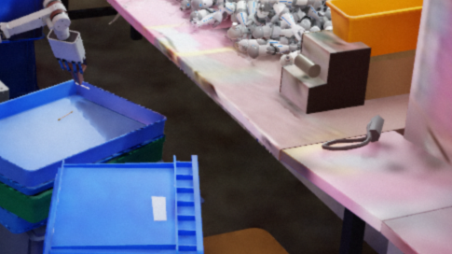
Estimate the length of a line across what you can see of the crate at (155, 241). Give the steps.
Physical span ≈ 34.0 cm
Edge pixels: (44, 247), (203, 247)
Span in pixels = 203 - 44 = 159 px
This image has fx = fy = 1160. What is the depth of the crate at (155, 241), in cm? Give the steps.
Depth = focal length · physical span / span in pixels = 1160 · 34.0 / 159 = 248.1 cm
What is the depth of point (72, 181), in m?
2.77
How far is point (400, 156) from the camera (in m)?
2.61
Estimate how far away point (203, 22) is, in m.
3.30
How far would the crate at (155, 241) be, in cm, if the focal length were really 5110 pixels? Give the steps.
Depth = focal length · physical span / span in pixels = 5110 · 34.0 / 159 = 1092.7 cm
